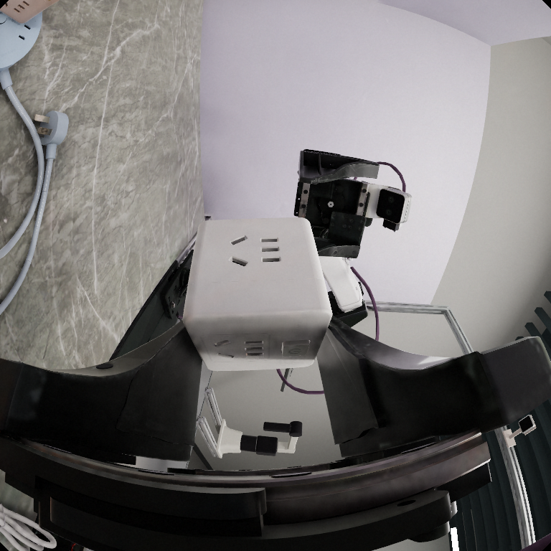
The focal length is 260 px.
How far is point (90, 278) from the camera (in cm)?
29.3
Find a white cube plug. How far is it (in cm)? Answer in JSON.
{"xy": [284, 305], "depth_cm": 9.9}
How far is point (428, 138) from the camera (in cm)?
62.7
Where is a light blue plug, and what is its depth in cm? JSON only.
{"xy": [52, 128], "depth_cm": 16.2}
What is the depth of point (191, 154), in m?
0.595
